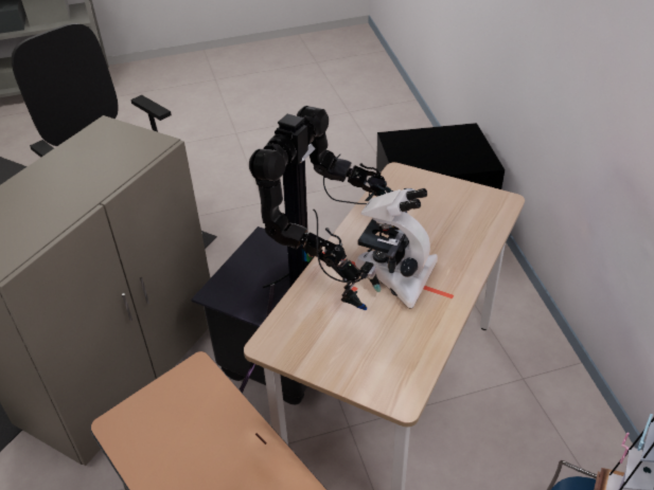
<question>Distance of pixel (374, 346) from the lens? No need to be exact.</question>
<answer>2.2 metres.</answer>
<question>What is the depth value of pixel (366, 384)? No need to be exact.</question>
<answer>2.1 metres.</answer>
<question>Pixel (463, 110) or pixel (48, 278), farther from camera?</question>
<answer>Pixel (463, 110).</answer>
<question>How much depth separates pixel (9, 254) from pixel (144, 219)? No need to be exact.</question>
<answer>0.4 metres.</answer>
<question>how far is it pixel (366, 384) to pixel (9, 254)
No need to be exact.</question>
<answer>1.2 metres.</answer>
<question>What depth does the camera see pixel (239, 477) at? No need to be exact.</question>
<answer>1.9 metres.</answer>
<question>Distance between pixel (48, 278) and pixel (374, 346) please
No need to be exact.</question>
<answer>1.1 metres.</answer>
